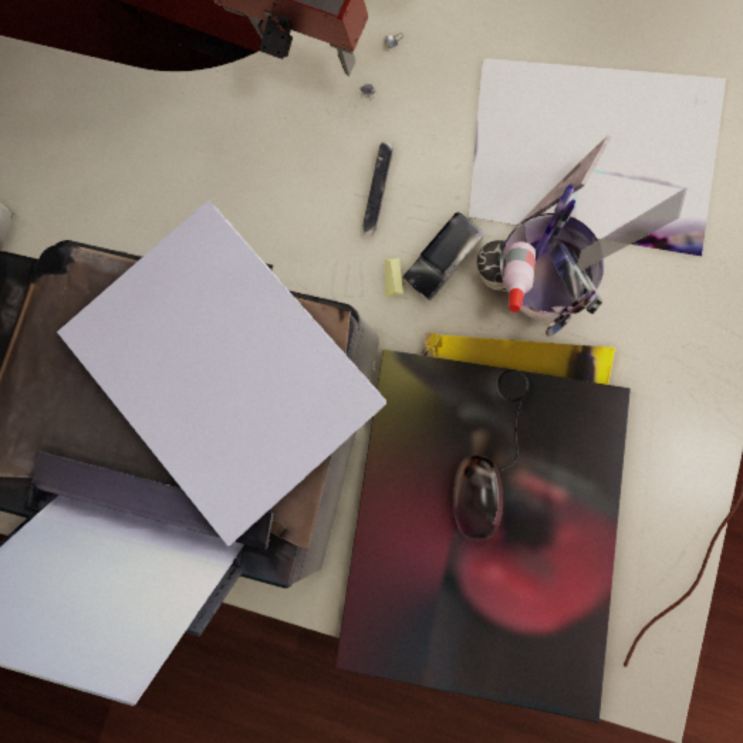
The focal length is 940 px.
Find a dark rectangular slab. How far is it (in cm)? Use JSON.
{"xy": [559, 539], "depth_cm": 108.4}
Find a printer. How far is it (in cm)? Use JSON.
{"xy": [147, 493], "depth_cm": 98.6}
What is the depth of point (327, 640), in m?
1.827
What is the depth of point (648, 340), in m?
1.140
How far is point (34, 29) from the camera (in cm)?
213.2
